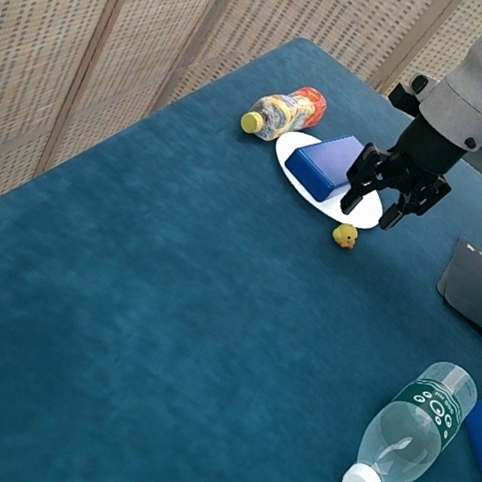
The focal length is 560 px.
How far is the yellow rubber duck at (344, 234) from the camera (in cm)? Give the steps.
Physical size ≈ 3.4 cm
Edge pixels: (333, 232), (357, 237)
Size in pixels = √((357 - 333)² + (237 - 232)²) = 25 px
Depth = focal length · physical size / size in pixels = 560 · 3.4 / 25 = 76.2 cm
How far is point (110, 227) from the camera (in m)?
0.589
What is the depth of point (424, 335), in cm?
75.3
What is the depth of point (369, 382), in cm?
63.1
